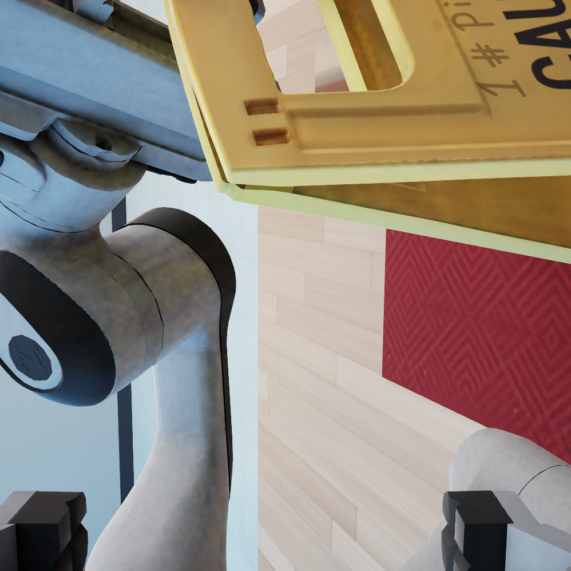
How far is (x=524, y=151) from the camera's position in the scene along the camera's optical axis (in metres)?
0.284

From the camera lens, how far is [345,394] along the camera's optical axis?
1866 millimetres

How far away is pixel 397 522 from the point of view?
1.650 metres

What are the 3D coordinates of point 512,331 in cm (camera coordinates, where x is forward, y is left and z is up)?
(124.0, -42.0, -8.5)

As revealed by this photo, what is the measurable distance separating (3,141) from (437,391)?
1252 millimetres

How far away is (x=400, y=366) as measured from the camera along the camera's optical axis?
5.227ft

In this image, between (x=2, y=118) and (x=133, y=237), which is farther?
(x=133, y=237)

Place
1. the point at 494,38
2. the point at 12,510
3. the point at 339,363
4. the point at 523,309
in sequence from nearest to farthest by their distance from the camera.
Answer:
the point at 12,510 → the point at 494,38 → the point at 523,309 → the point at 339,363

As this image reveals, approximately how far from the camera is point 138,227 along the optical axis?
1.568ft

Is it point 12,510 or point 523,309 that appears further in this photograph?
point 523,309

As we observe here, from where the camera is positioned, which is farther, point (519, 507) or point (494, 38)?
point (494, 38)

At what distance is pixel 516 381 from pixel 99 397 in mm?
987

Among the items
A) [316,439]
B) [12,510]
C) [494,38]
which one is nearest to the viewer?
[12,510]

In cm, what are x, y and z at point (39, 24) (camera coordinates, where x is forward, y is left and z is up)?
(30.0, 11.0, 11.6)

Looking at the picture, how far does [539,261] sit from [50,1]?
102.4 cm

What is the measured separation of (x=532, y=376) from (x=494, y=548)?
1149mm

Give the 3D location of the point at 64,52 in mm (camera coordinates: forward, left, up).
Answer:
(317, 104, 110)

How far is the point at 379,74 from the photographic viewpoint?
378 mm

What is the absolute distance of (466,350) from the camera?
1365 mm

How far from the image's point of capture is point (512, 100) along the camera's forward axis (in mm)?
301

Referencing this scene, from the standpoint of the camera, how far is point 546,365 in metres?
1.169

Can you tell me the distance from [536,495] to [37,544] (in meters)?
0.635

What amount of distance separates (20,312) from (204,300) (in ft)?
0.434
